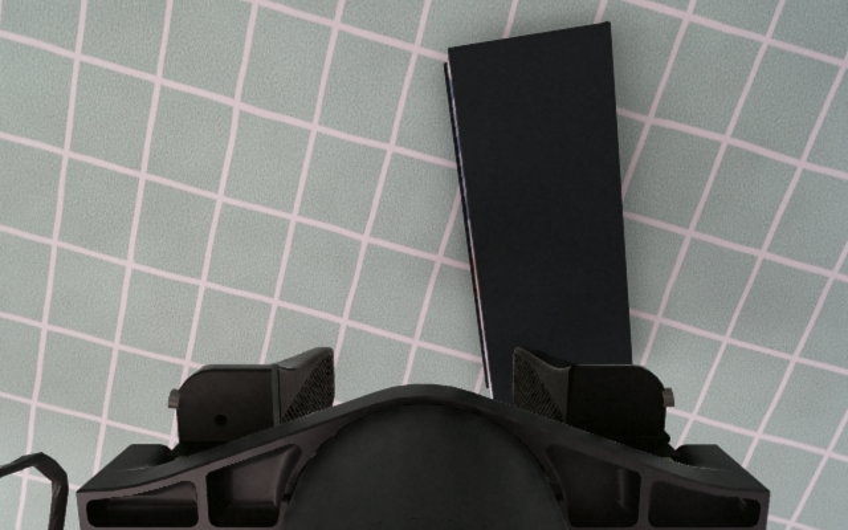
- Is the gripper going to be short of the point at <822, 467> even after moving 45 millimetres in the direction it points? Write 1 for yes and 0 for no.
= 1
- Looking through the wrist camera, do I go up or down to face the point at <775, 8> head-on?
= up
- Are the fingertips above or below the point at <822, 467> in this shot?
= above
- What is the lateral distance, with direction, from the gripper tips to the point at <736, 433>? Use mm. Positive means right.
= 174
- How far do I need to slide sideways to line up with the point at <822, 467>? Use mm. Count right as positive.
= 224
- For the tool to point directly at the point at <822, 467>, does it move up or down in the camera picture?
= down
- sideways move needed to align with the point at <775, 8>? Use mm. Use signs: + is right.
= 163
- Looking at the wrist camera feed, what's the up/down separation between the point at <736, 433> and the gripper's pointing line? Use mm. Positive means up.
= -61
